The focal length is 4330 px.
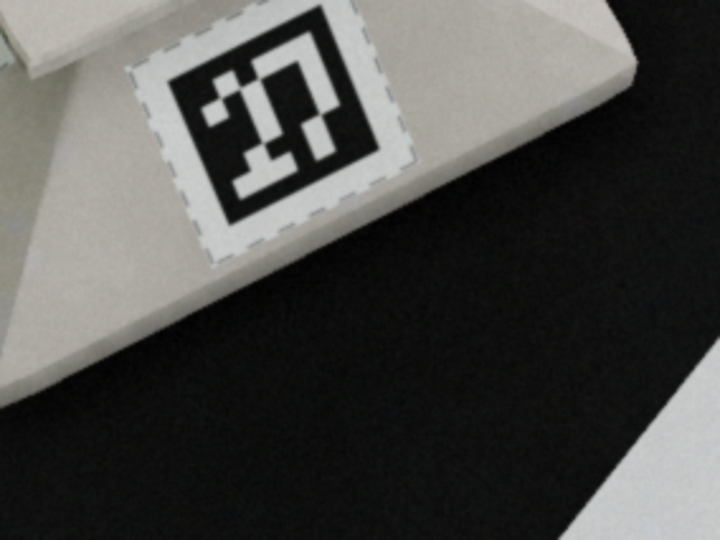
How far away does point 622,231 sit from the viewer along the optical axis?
1.643 feet

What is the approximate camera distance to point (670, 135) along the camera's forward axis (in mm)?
504

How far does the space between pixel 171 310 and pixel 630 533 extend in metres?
0.057

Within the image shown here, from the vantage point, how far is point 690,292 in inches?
19.64

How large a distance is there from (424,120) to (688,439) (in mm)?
47

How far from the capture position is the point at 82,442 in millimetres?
492

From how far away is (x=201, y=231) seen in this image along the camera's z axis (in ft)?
1.590

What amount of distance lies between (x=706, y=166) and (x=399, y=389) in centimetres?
4.5

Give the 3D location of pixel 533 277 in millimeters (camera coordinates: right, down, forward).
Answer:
(20, 1, 499)

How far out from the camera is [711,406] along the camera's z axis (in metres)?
0.494

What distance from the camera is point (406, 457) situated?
492mm

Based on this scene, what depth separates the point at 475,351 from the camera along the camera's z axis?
49.6cm

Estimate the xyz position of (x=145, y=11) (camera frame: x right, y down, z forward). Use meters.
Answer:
(-0.022, -0.026, 0.441)

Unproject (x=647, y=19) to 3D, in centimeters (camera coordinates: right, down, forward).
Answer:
(3.4, -2.9, 50.8)

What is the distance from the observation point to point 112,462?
491 millimetres
